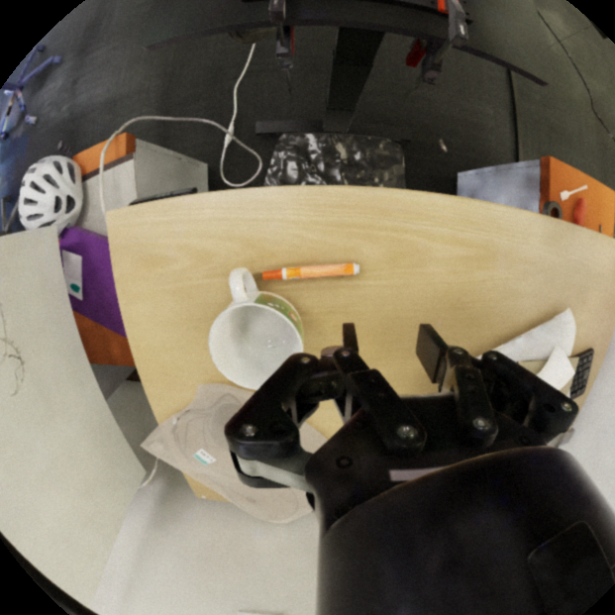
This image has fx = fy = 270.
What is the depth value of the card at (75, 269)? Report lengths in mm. Close to 497 mm.
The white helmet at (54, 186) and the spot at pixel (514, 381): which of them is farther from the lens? Looks like the white helmet at (54, 186).
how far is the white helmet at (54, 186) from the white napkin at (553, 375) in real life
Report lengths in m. It's about 1.133 m.
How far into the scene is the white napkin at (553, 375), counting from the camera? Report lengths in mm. The camera is 366 mm from the white napkin at (553, 375).
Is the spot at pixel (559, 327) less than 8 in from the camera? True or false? false
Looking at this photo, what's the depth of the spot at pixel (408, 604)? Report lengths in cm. The depth is 1.9 cm.
